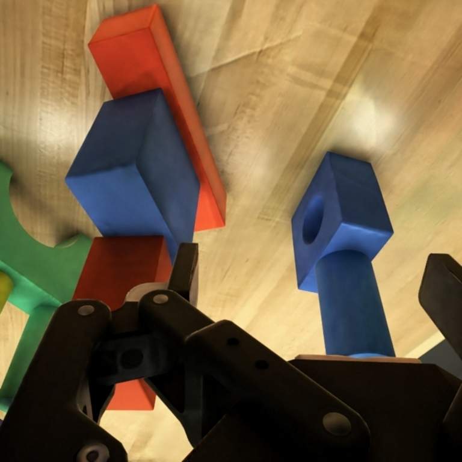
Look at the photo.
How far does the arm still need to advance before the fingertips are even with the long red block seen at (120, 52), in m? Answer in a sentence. The remaining forward travel before the fingers are even with the long red block seen at (120, 52) is 0.094 meters.
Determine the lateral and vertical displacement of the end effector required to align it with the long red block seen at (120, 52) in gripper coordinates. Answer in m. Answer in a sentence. To center the long red block seen at (120, 52) on the tool axis, the gripper moves 0.091 meters to the left and 0.074 meters up.
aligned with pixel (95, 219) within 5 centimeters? Nope.
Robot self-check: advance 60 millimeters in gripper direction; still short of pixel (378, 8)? Yep.
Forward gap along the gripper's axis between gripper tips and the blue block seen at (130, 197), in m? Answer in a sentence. Only counting the approach direction, the blue block seen at (130, 197) is forward of the fingertip plane by 0.037 meters.
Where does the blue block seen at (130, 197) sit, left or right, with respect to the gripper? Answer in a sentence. From the hand's current position, the blue block seen at (130, 197) is to the left.
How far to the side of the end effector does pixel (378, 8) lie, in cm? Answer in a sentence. To line the gripper up with pixel (378, 8), it needs to move 5.5 centimeters to the right.
